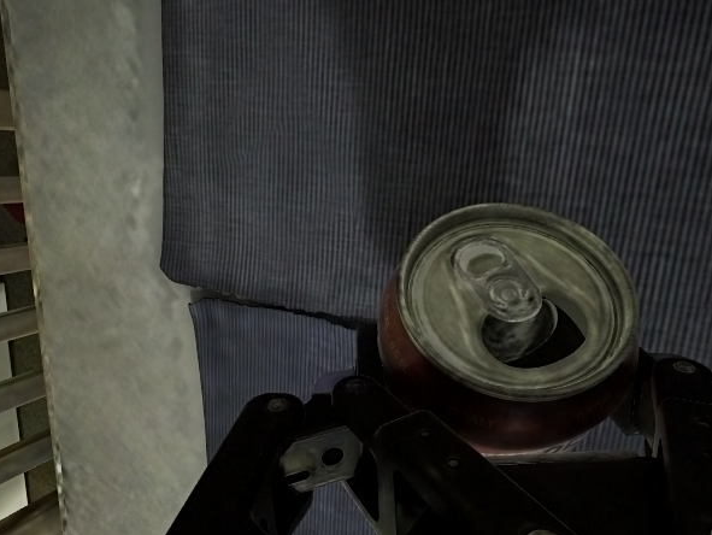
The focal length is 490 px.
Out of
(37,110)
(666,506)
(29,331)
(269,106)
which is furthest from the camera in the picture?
(29,331)

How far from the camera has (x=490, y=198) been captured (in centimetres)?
23.8

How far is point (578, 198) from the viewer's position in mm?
224

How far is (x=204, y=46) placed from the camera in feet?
0.906

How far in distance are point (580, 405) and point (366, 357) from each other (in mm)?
55

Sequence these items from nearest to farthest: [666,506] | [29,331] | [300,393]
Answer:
[666,506], [300,393], [29,331]

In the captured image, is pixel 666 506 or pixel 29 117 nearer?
pixel 666 506

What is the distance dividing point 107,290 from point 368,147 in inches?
8.73

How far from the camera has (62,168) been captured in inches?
13.35

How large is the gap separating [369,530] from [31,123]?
357 mm

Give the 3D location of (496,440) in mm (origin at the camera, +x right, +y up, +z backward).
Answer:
(31, -38, -106)

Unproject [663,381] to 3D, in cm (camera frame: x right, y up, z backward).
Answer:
(6.9, -2.5, -10.9)

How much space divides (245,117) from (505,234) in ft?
0.640

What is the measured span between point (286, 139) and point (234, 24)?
0.068 metres

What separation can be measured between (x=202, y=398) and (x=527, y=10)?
0.297 metres

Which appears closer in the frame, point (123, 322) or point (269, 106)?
point (269, 106)

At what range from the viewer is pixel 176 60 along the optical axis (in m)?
0.284

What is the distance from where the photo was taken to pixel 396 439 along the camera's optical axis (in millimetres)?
90

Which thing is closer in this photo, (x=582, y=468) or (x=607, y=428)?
(x=582, y=468)

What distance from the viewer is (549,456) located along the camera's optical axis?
0.091 m

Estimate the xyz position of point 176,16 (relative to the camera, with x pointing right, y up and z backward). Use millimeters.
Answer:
(-102, 143, -278)

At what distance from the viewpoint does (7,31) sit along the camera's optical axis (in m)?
0.330

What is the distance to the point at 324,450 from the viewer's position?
0.366 feet
